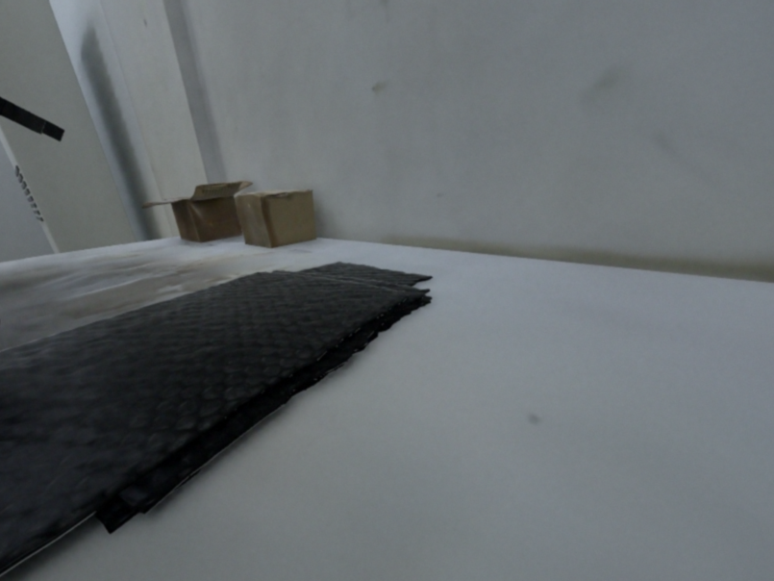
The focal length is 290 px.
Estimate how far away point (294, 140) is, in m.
0.648
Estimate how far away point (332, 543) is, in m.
0.094
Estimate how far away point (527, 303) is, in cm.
26.3
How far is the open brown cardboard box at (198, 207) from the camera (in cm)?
70.7
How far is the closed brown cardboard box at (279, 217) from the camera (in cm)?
62.3
